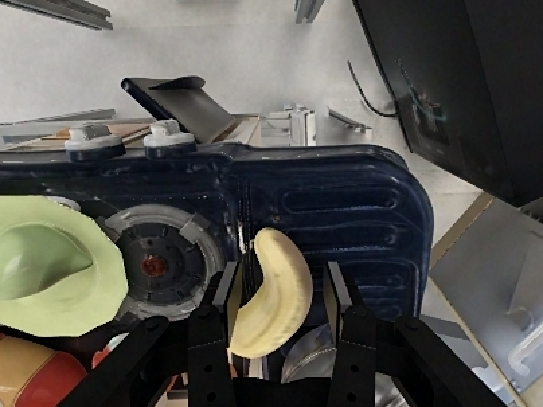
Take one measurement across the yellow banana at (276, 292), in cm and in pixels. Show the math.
Actual size ~ 7.0 cm
Edge pixels: (261, 355), (290, 240)
Size in pixels = sqrt((290 - 261)**2 + (355 - 240)**2) = 119 px
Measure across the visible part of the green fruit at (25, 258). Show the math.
Actual size ~ 3.5 cm
Edge pixels: (10, 228), (43, 291)
Size in pixels = sqrt((43 - 10)**2 + (291 - 228)**2) = 71 px
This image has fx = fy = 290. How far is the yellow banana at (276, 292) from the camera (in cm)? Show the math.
Distance = focal length * actual size / size in pixels = 290 * 7.0 / 119 = 17.1 cm
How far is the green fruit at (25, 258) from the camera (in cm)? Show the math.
Distance = focal length * actual size / size in pixels = 290 * 3.5 / 71 = 14.3 cm
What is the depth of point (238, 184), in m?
0.169
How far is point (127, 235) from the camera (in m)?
0.173
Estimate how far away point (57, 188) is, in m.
0.169
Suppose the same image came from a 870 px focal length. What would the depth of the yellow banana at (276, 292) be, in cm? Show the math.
Distance = focal length * actual size / size in pixels = 870 * 7.0 / 119 = 51.2 cm
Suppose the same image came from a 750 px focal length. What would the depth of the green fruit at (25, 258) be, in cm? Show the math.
Distance = focal length * actual size / size in pixels = 750 * 3.5 / 71 = 37.0 cm
